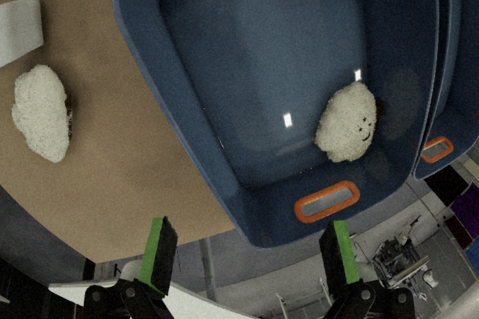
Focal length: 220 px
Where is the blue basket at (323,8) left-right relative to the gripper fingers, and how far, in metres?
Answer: Roughly 0.07 metres to the right for the blue basket at (323,8).
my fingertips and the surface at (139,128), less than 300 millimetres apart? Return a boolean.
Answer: true
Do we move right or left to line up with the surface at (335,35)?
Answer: Easy: right.
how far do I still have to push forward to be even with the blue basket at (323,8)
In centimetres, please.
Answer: The blue basket at (323,8) is 13 centimetres ahead.
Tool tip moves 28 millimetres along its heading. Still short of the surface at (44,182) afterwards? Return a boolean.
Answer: true
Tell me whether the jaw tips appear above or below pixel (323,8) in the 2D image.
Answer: The jaw tips appear below pixel (323,8) in the 2D image.
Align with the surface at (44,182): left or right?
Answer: left
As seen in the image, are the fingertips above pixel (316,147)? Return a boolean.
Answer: False.
